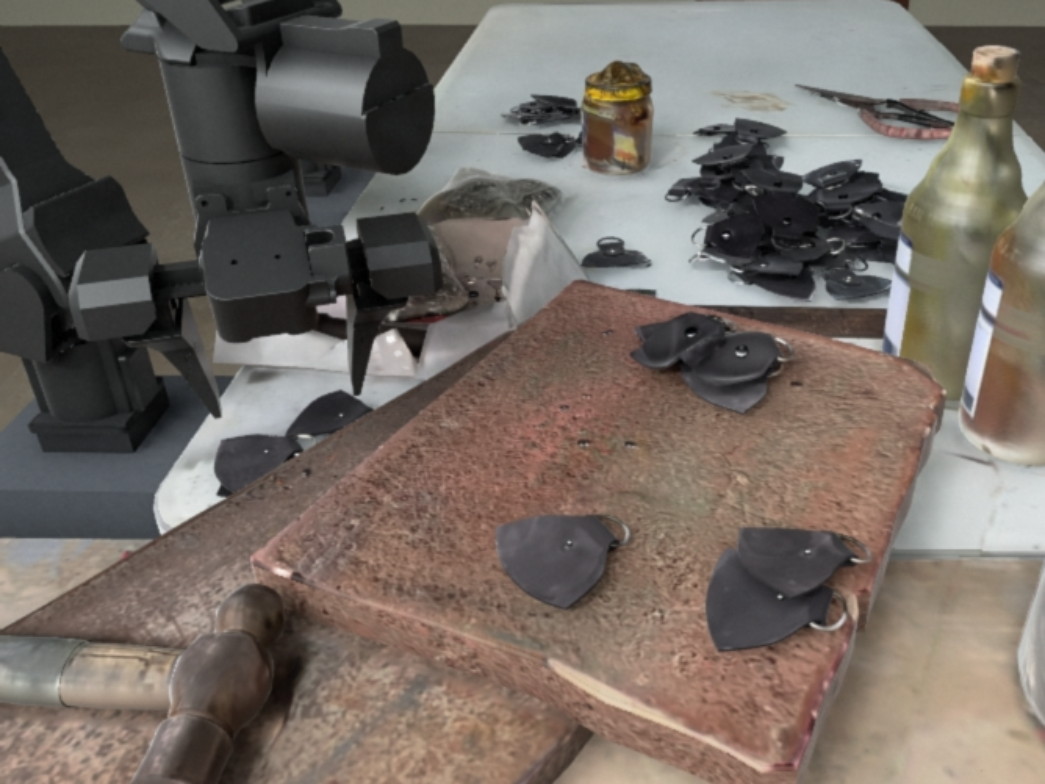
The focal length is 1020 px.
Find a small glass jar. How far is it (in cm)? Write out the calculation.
Pixel: (614, 144)
Endpoints: (615, 175), (617, 100)
Apparent size = sqrt((617 - 615)^2 + (175 - 100)^2) = 75 px
Actual size: about 7.7 cm
Distance = focal length * actual size / apparent size = 1020 * 7.7 / 75 = 104.7 cm
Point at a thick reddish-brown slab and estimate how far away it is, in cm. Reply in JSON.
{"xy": [584, 442], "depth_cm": 56.2}
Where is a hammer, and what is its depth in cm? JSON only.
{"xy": [230, 695], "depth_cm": 41.7}
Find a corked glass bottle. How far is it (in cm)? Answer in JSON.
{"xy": [1019, 404], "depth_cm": 61.4}
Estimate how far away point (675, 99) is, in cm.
133.3
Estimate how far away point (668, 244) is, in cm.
93.4
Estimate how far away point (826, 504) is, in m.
0.516
